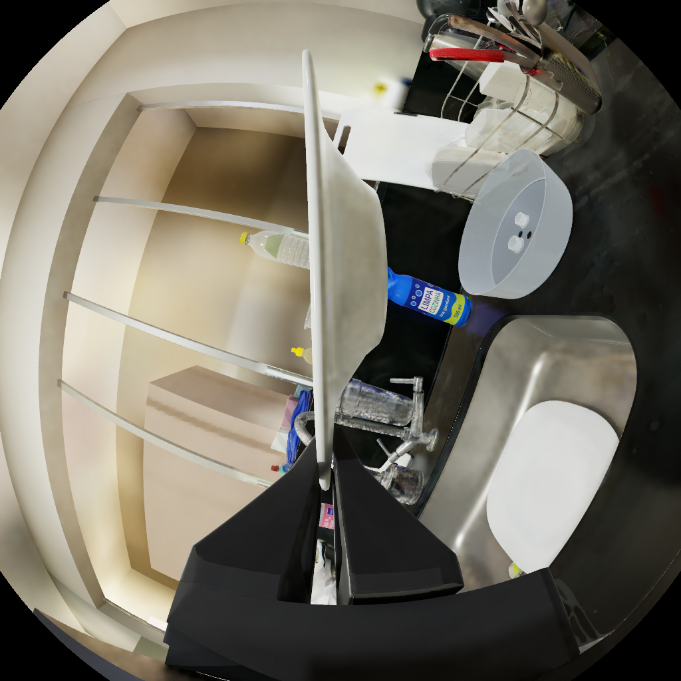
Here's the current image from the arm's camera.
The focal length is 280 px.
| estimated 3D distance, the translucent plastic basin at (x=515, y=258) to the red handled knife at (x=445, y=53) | 34 cm. |
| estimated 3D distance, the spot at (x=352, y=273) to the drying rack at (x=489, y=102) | 78 cm. |
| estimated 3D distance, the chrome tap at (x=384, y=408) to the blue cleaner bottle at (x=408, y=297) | 22 cm. |
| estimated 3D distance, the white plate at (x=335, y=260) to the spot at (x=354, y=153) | 67 cm. |
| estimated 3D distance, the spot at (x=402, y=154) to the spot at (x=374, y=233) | 63 cm. |
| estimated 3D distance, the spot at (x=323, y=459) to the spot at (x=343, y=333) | 5 cm. |
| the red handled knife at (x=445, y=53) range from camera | 21 cm. |
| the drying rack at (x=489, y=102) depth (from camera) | 47 cm. |
